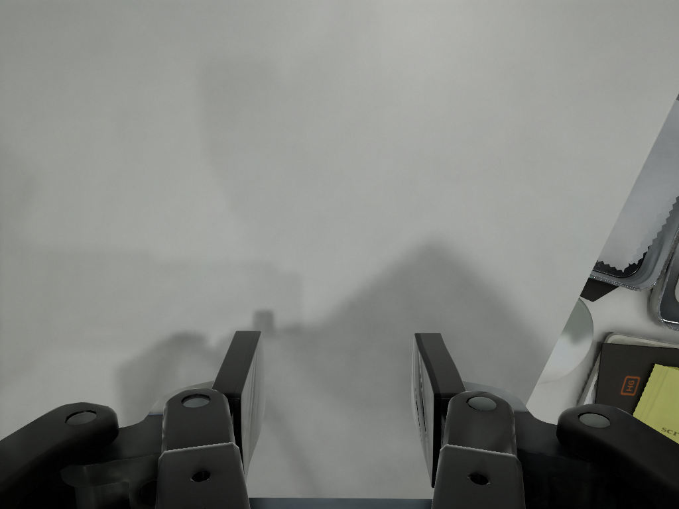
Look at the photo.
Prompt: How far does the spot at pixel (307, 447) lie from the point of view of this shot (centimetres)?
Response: 22.7 cm

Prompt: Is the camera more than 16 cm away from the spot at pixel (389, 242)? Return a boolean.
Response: true

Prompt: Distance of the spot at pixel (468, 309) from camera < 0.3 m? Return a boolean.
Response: true

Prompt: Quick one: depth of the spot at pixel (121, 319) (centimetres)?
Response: 21.8 cm

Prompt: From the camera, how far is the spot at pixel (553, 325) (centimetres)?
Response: 21.1 cm

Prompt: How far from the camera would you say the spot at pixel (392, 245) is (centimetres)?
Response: 20.7 cm

